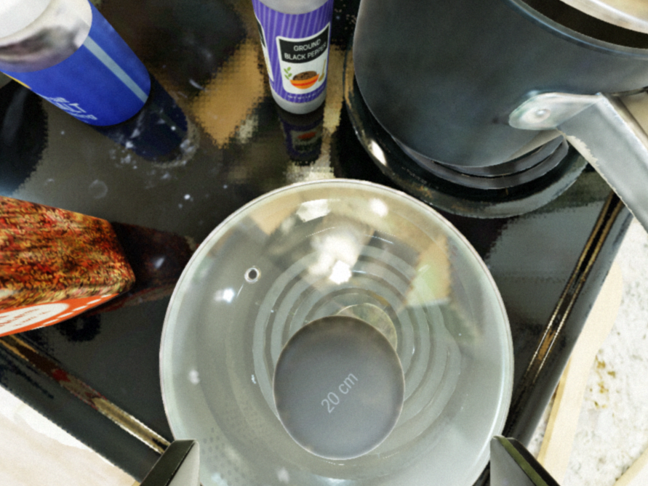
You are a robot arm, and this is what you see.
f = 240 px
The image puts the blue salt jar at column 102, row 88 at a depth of 6.3 in.
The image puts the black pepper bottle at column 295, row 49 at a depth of 5.3 in.
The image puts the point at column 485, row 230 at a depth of 7.7 in.
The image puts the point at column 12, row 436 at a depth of 39.1 in.
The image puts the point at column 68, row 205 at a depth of 7.2 in.
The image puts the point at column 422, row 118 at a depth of 5.6 in.
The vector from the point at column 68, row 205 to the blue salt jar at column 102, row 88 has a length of 3.4 in.
